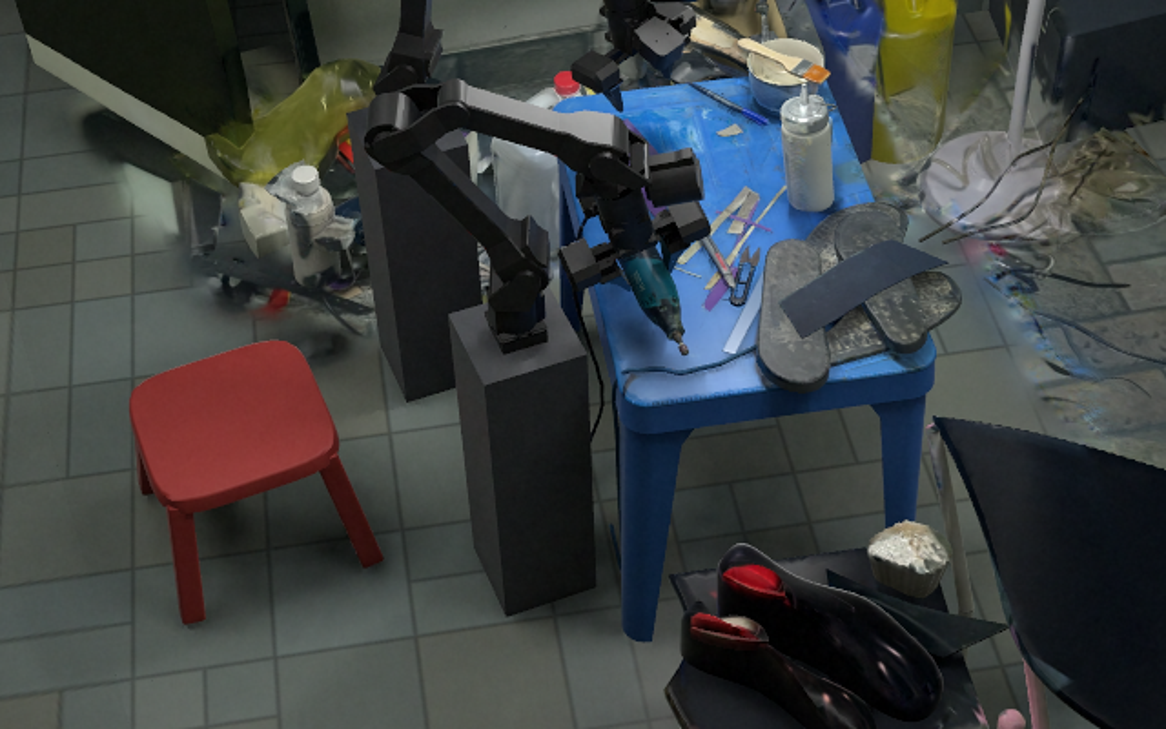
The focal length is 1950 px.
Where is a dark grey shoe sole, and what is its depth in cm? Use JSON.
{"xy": [908, 316], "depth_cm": 248.5}
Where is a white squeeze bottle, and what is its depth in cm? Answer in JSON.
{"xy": [813, 170], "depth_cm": 261.5}
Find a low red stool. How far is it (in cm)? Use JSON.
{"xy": [235, 452], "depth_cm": 272.2}
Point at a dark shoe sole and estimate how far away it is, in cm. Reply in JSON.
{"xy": [806, 365], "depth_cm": 243.0}
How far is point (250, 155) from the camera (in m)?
3.399
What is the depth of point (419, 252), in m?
2.901
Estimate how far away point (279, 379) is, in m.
2.816
